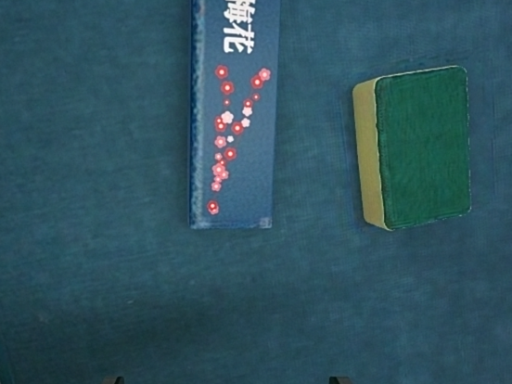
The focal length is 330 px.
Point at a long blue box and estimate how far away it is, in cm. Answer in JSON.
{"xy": [218, 108], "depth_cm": 19.8}
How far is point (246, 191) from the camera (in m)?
0.21
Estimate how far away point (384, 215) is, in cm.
23.5
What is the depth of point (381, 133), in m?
0.22
